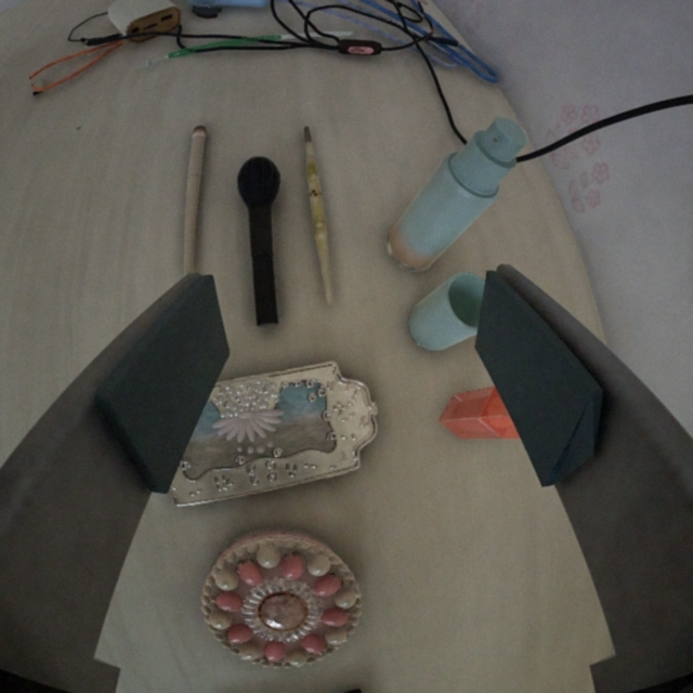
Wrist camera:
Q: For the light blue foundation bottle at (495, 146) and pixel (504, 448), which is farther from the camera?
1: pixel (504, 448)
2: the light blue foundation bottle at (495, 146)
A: 1
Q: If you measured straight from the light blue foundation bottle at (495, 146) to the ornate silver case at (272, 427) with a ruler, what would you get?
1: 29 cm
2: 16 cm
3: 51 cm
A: 2
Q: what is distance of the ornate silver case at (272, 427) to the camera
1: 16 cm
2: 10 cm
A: 1
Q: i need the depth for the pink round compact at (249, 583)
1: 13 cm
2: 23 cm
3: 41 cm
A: 1
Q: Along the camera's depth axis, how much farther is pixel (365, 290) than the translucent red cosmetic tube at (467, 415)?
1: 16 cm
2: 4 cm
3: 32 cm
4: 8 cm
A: 2
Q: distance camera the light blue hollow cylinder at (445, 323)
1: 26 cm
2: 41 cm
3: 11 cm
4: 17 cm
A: 4
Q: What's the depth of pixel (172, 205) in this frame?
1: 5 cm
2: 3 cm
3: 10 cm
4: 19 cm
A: 4
